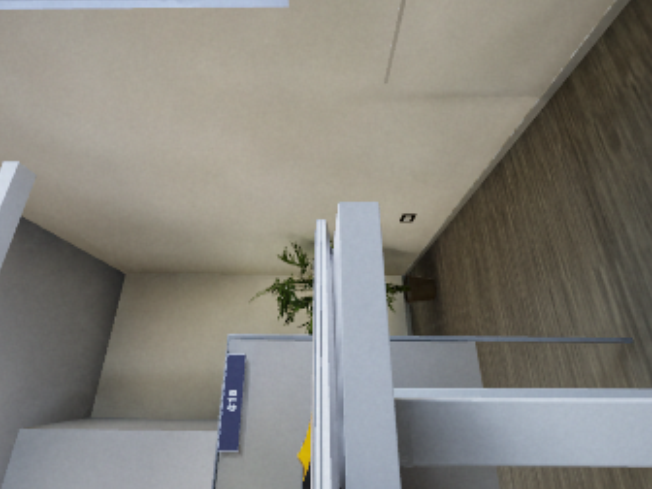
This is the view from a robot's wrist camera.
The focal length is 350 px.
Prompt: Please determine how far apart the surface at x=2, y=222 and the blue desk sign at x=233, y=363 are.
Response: roughly 0.965 m

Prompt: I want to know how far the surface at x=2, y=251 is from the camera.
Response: roughly 1.168 m

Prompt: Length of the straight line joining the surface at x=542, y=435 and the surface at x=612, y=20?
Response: roughly 1.280 m

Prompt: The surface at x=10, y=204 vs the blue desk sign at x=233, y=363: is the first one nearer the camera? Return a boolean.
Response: false

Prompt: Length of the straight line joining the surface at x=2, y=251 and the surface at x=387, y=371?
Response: roughly 1.505 m

